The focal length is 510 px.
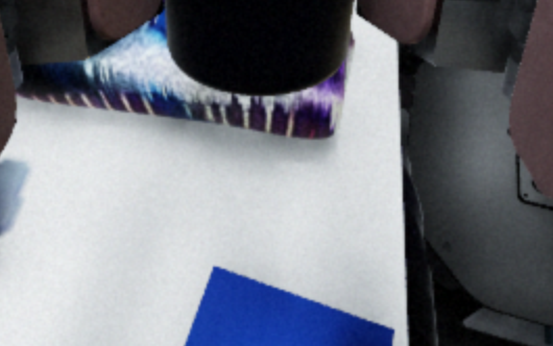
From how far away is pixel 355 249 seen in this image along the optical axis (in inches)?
10.91

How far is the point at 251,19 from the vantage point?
119mm

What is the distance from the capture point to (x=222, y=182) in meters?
0.289

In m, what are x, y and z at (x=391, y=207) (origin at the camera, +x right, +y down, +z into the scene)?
(0.060, 0.015, 0.288)

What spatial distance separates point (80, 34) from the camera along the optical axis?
0.337ft

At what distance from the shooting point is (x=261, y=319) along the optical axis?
0.745ft

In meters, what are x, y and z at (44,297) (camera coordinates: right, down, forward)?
(-0.116, 0.059, 0.258)

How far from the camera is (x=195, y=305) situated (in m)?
0.261

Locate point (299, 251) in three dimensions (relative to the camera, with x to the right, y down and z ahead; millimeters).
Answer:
(10, 37, 275)

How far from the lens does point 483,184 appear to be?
85.2 cm

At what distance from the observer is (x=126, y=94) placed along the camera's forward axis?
0.871 ft

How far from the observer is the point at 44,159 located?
0.289 m
